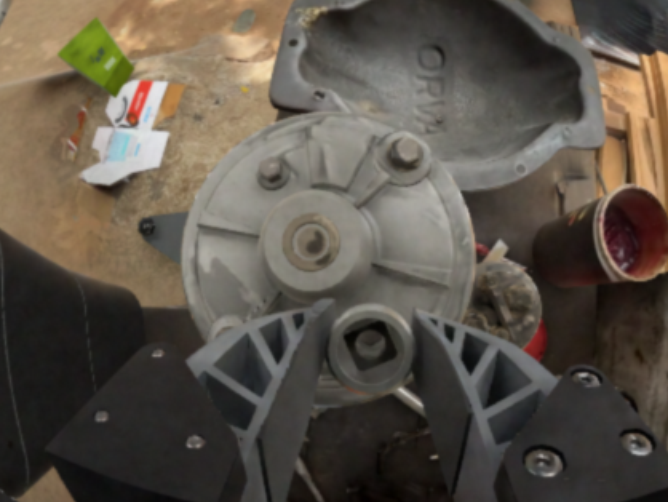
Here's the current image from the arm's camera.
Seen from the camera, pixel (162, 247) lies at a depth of 52 inches.
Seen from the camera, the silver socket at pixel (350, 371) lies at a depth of 4 inches.
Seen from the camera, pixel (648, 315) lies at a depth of 15 inches.
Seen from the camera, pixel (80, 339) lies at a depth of 12 inches.
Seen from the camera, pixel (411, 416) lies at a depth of 20 inches.
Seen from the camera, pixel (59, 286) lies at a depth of 11 inches.
